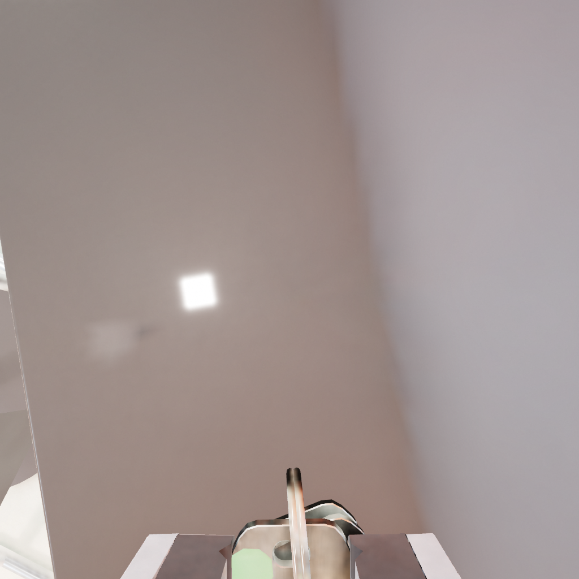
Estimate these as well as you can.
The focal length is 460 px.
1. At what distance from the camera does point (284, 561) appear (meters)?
Maybe 0.078 m.
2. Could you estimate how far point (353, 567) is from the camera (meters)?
Around 0.074 m.
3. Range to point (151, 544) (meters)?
Roughly 0.074 m from the viewpoint.
